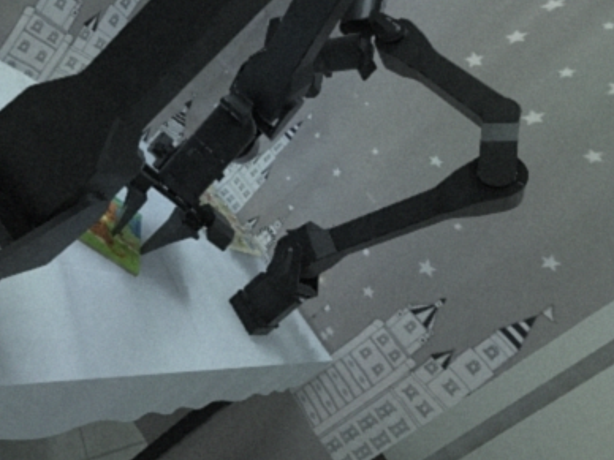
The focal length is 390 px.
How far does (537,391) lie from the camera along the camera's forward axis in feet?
2.585

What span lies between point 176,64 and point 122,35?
36mm

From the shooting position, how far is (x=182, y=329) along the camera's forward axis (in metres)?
0.454

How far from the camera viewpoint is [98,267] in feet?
1.275

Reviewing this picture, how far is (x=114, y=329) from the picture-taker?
0.352m

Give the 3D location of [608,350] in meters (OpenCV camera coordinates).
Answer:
(0.415, 0.165, 0.770)

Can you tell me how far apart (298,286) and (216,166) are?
8.77 inches

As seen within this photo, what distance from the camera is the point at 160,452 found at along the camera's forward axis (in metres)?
0.831

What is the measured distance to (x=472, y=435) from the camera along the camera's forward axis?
2.624 ft

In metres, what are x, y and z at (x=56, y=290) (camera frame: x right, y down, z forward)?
(-0.231, 0.056, 0.315)

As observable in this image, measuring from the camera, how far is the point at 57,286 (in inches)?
12.57

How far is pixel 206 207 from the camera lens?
1.588 feet

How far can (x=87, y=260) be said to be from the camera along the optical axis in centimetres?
38.0

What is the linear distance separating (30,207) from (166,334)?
0.274 m

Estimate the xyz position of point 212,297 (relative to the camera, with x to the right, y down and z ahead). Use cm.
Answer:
(-15.0, 9.7, 57.5)

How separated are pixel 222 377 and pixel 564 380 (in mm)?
554

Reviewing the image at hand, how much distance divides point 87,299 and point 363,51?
53.4cm

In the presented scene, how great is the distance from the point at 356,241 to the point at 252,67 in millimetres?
281
